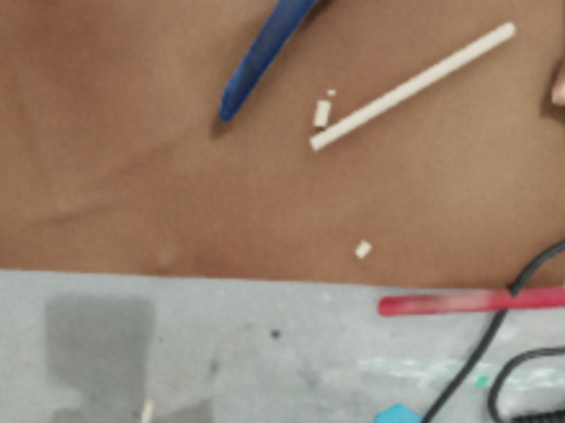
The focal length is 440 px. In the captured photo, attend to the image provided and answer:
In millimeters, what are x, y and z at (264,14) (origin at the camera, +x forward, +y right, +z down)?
(173, -9, -63)

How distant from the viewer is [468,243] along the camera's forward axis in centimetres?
20.1

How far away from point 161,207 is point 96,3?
0.239 ft

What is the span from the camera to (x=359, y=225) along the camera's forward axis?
195 millimetres

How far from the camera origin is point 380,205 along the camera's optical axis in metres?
0.193

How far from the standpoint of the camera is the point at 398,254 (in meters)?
0.199

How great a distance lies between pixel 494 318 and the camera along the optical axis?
20.6cm

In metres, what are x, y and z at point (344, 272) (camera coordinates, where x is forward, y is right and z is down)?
(0.199, 0.026, 0.030)

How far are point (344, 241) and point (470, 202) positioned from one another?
5.1 centimetres

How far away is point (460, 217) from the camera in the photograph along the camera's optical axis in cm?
19.8

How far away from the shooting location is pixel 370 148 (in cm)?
18.8

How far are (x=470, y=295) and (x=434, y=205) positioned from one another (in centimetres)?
4.4

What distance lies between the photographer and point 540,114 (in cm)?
19.2

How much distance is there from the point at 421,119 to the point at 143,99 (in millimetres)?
105

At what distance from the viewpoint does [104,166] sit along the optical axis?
0.587 ft

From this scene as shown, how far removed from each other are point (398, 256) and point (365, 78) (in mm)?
72

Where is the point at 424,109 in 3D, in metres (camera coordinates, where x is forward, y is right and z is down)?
(0.187, 0.050, -0.033)

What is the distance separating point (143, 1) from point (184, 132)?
4.4 cm
